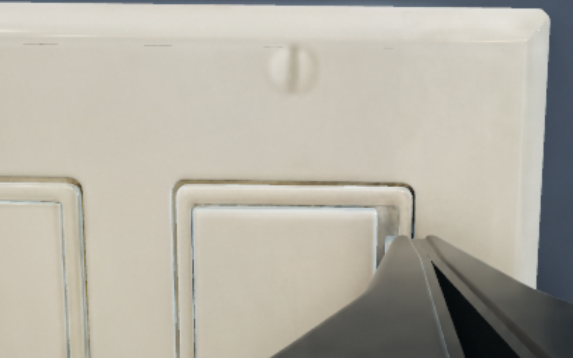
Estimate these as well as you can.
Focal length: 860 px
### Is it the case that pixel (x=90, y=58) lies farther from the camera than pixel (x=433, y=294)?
Yes

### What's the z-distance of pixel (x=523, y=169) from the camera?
Approx. 11.5 centimeters

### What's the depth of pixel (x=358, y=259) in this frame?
Approx. 11.8 centimeters

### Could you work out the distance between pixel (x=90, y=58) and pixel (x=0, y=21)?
Approx. 1.3 centimeters

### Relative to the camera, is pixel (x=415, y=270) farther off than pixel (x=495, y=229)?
No

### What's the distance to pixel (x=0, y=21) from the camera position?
Approx. 11.9 centimeters

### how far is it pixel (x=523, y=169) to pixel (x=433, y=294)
Approx. 4.8 centimeters

